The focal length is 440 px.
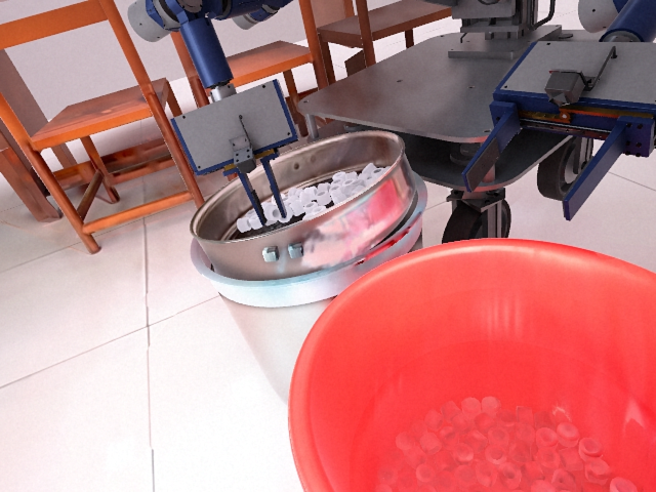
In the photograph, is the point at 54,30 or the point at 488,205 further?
the point at 54,30

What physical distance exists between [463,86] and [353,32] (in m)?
0.738

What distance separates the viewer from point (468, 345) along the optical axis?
56.4 centimetres

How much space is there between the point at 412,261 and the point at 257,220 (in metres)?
0.311

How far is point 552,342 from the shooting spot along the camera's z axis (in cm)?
51.8

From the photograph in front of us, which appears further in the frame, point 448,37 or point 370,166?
point 448,37

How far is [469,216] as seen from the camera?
0.797 m

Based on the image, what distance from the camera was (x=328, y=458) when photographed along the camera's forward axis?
0.381 metres

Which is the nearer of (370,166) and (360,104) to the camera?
(370,166)

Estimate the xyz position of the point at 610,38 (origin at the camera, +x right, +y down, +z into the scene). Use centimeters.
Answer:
(27.7, -20.4, 42.7)

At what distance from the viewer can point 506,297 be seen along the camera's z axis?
51.7cm

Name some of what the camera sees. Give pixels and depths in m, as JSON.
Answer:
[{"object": "wooden seat", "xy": [53, 21], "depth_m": 1.060}]

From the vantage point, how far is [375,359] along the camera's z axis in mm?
515

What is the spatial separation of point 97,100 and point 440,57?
1135 millimetres

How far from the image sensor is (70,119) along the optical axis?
1328 mm

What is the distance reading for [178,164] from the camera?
1.309 m

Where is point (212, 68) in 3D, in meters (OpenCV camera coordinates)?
(-0.151, -0.233, 0.569)

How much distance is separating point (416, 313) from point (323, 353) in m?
0.155
